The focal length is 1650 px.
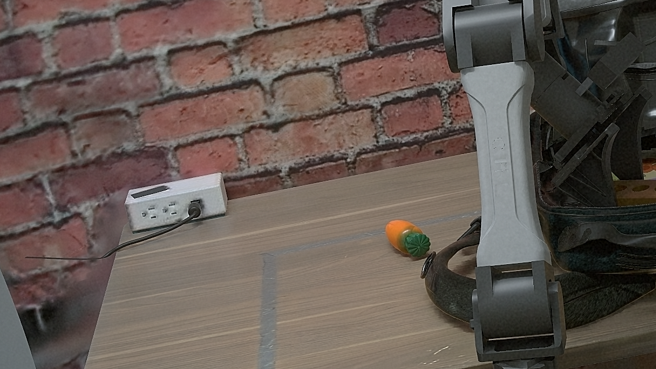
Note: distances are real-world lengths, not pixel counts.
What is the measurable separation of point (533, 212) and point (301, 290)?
518mm

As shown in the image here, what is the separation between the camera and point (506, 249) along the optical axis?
1.560 meters

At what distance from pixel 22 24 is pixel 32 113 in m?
0.131

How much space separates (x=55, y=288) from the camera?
242.7 cm

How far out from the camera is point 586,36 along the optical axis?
1.980m

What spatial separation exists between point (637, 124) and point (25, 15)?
90.4 cm

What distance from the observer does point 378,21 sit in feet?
7.717

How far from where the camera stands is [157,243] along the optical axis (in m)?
2.303

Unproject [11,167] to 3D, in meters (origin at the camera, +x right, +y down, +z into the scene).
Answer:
(-0.454, -0.024, 2.378)

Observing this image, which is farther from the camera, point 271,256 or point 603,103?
point 271,256

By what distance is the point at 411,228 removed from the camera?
6.756 feet

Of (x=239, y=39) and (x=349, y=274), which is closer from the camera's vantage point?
(x=349, y=274)

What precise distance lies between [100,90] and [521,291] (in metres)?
0.978

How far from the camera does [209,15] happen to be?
2332 mm

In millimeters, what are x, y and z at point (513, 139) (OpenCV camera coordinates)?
(177, -42, 1576)

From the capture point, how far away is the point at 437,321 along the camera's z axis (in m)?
1.855

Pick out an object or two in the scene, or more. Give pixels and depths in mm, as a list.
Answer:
- toy carrot (403,240): 2056 mm
- white power outlet box (164,208): 2353 mm

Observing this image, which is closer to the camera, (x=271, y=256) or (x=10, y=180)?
(x=271, y=256)
